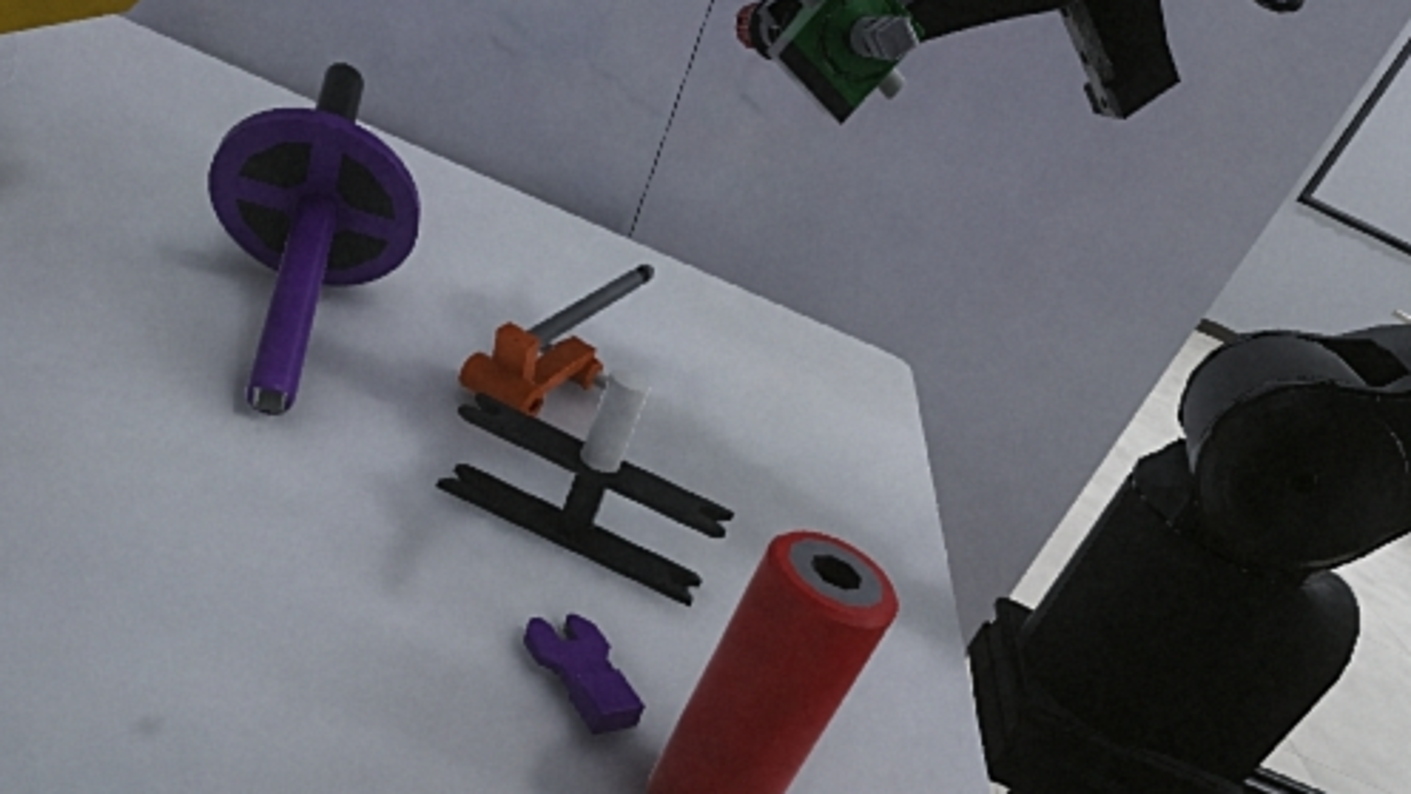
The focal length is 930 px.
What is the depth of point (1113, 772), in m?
0.35
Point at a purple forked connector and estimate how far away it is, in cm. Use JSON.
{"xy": [570, 658], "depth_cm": 24.5}
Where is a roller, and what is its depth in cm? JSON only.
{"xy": [809, 627], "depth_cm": 18.2}
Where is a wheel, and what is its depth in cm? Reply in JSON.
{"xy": [317, 172], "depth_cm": 33.5}
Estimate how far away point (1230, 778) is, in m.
0.35
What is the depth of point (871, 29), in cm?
19.1
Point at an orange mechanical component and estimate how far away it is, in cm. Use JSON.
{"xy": [570, 360], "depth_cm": 37.3}
